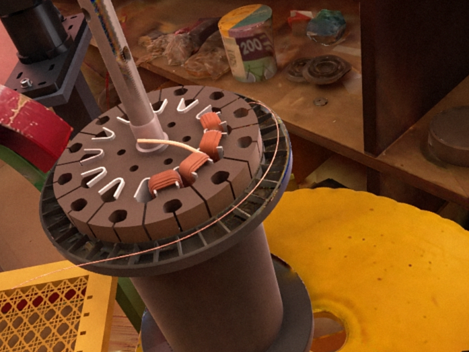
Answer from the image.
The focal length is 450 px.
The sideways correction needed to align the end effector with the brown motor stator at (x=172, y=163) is 2.0 cm left.
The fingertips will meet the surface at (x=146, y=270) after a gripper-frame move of 3.1 cm left, 5.9 cm down and 12.8 cm forward.
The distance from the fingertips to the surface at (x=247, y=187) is 16.4 cm.
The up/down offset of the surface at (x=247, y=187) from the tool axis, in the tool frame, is 2.6 cm down.
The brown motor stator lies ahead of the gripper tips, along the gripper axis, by 17.5 cm.
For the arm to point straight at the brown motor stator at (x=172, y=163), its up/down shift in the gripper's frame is 1.7 cm down.
